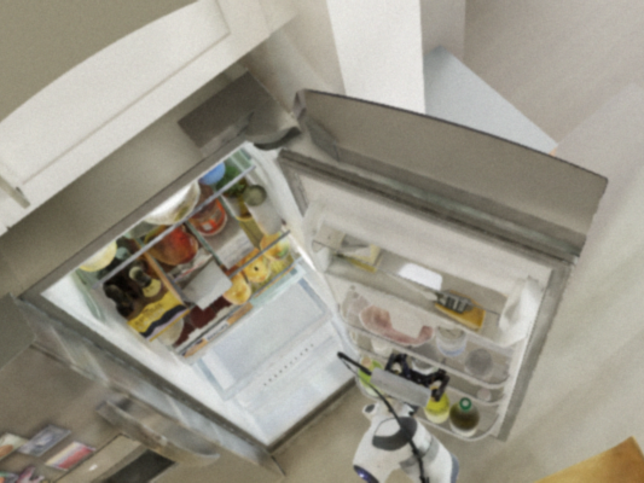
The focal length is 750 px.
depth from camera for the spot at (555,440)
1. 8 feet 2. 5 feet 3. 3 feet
1

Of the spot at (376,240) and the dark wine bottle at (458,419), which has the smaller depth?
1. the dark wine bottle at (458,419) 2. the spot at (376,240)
2

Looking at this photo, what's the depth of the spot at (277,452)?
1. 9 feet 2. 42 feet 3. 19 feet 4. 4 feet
1

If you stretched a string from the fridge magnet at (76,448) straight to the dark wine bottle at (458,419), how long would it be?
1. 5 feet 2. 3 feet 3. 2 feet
2

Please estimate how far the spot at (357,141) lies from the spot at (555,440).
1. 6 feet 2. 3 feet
1

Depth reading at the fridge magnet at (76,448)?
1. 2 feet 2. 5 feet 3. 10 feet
2

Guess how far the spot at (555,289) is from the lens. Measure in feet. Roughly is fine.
4 feet

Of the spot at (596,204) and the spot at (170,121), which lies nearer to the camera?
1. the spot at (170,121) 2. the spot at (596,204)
2

